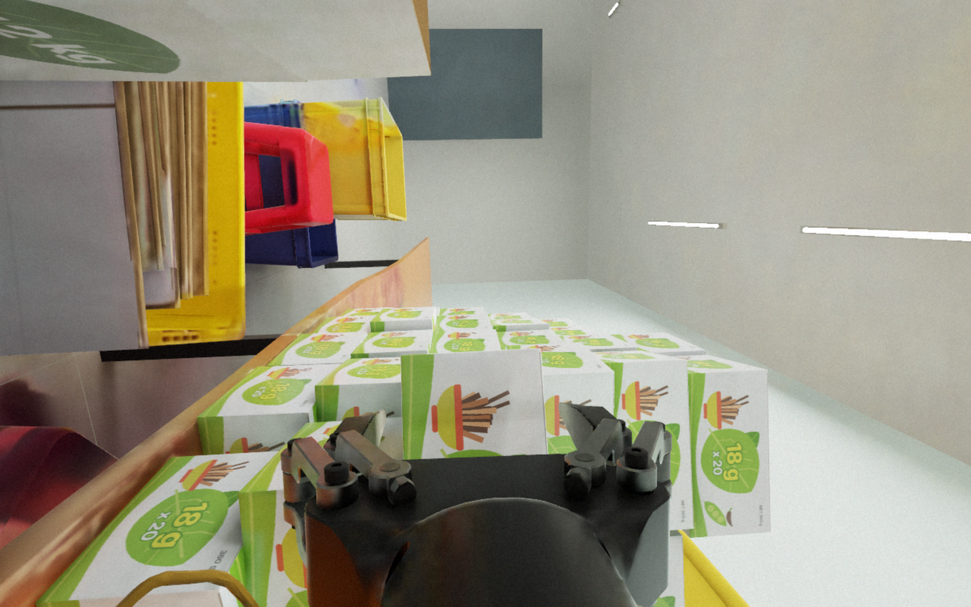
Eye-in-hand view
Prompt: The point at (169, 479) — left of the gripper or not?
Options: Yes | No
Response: Yes

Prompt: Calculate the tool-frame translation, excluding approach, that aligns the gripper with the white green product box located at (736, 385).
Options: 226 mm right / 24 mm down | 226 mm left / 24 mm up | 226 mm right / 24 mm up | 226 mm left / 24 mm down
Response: 226 mm right / 24 mm down

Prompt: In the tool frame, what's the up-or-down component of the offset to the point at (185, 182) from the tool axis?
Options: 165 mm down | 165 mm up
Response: 165 mm up

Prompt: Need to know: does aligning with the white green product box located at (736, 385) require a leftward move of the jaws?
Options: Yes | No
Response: No

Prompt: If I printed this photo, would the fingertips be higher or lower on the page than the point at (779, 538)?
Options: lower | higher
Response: higher

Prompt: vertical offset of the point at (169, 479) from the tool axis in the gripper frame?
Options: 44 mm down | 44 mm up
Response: 44 mm down

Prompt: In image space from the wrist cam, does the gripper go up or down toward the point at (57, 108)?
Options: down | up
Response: up

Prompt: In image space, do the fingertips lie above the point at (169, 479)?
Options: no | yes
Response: yes

